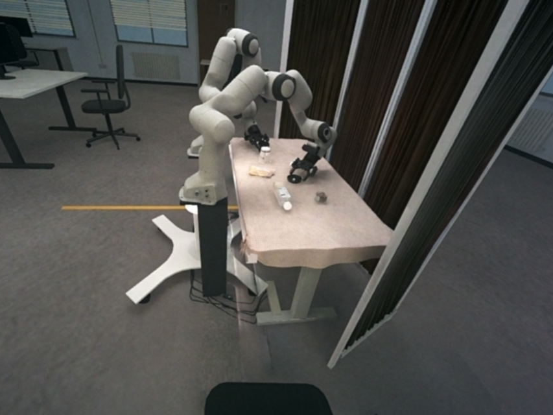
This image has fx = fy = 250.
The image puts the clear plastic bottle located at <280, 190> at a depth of 119.7 cm.
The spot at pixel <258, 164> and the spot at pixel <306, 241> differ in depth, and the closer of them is the spot at pixel <306, 241>.
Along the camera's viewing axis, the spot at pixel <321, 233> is 105.2 cm out.
